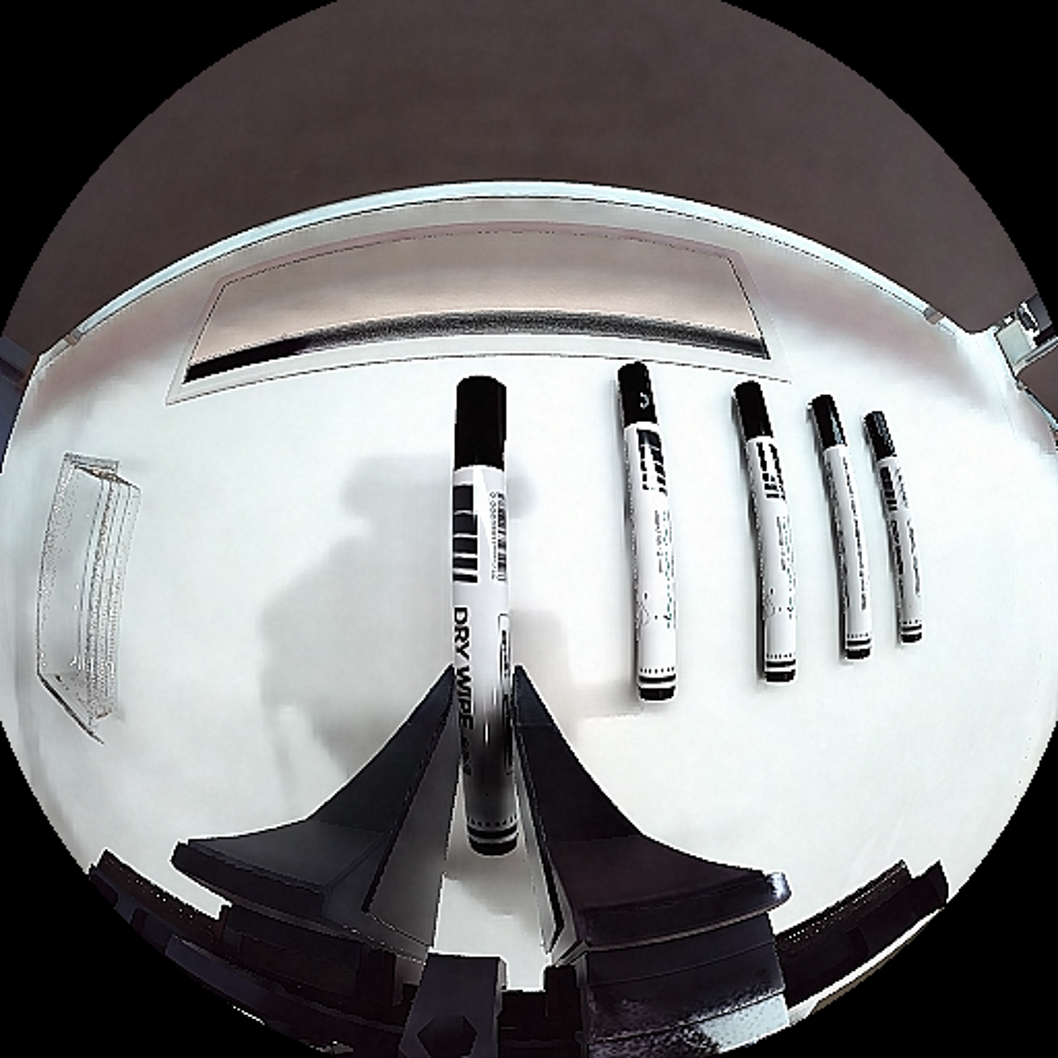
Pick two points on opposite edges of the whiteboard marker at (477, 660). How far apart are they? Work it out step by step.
True span ≈ 1.4 cm
Edge pixels: (455, 661), (510, 659)
Span in pixels = sqrt((510 - 455)^2 + (661 - 659)^2) = 55 px
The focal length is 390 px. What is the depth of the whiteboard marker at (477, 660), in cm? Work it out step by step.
Distance from the camera = focal length * true span / span in pixels = 390 * 1.4 / 55 = 9.9 cm
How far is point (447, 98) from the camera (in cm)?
11.5
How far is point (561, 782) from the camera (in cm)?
5.9
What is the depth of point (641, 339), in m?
0.180
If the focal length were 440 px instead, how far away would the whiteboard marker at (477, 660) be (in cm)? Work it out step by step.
Distance from the camera = focal length * true span / span in pixels = 440 * 1.4 / 55 = 11.2 cm
